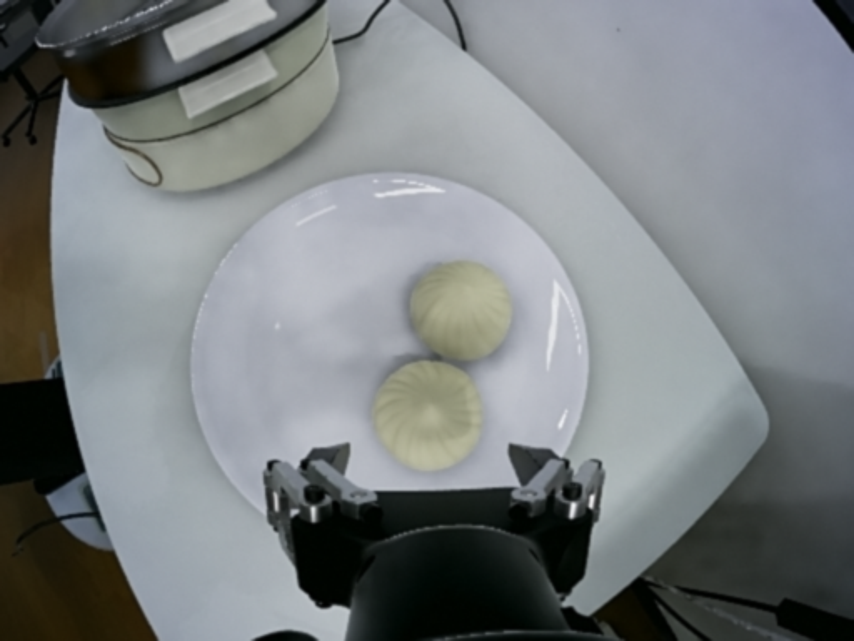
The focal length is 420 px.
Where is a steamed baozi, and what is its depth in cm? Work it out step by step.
Position in the image: (446, 316)
Edge pixels: (410, 310), (512, 310)
Size in pixels = 512 - 410 = 102 px
Physical size ~ 7.5 cm
Depth = focal length * physical size / size in pixels = 420 * 7.5 / 102 = 30.9 cm
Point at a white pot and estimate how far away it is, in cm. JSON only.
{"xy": [254, 72], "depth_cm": 26.3}
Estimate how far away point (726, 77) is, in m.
0.226
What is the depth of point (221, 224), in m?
0.369
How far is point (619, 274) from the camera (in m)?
0.364
